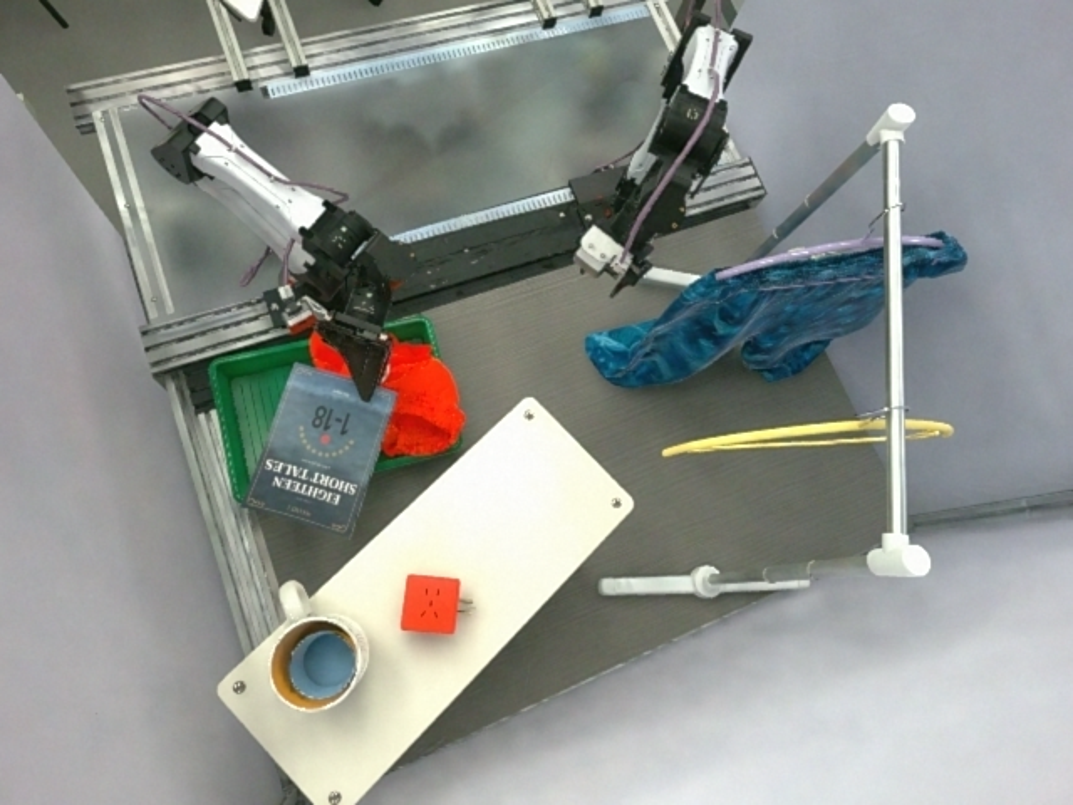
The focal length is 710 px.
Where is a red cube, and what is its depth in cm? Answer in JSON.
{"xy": [425, 597], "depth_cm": 78.3}
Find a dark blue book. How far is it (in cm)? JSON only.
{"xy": [314, 445], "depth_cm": 96.6}
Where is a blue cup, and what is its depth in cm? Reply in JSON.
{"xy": [334, 659], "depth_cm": 79.6}
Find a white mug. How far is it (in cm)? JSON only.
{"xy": [279, 653], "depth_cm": 71.6}
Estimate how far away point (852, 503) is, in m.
1.339
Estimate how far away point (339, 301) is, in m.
1.262
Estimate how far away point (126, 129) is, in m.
1.309
